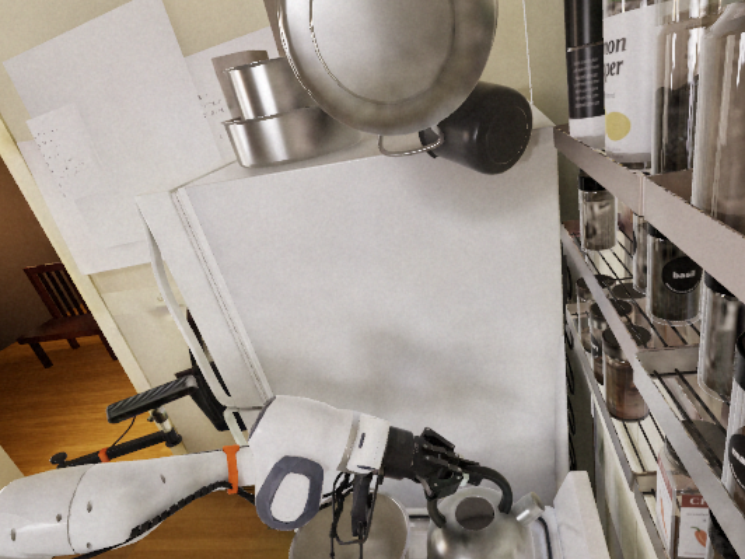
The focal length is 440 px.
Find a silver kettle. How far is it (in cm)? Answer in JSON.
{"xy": [481, 527], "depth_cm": 85.7}
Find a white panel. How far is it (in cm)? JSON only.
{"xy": [220, 338], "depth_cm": 91.2}
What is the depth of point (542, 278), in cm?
76.6
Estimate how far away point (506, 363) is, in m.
0.861
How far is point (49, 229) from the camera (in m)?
1.784
